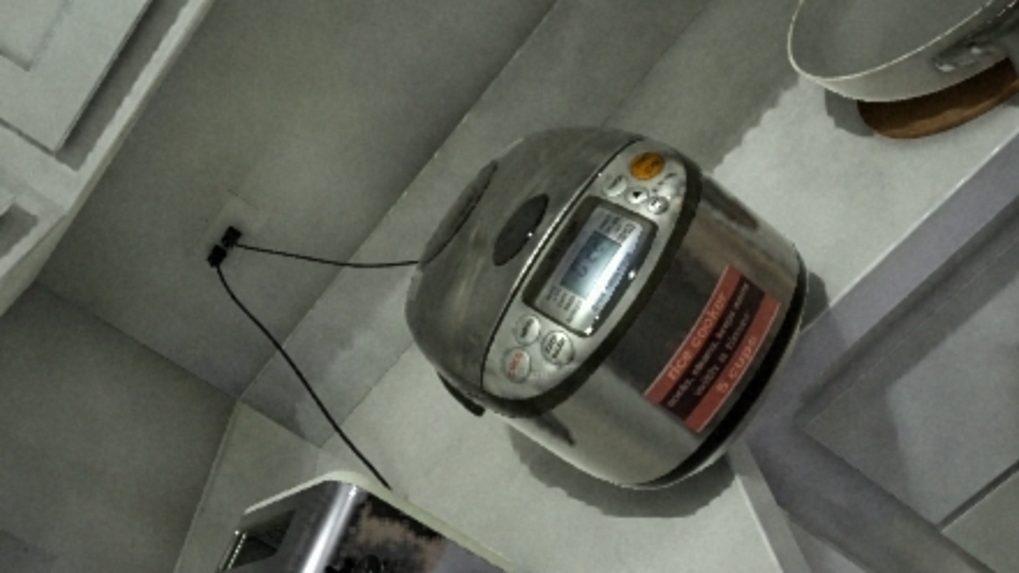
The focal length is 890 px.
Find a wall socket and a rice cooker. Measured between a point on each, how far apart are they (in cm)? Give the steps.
Wall socket: at (216, 225), depth ≈ 129.7 cm
Rice cooker: at (588, 350), depth ≈ 54.1 cm
Difference in the image plane ≈ 43.9 cm
Depth difference = 129.7 - 54.1 = 75.6 cm
Distance = √(difference in the image plane² + depth difference²) = √(43.9² + 75.6²) = 87.4 cm
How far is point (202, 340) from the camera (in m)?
1.38
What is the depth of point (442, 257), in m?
0.68
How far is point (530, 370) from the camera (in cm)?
55.5
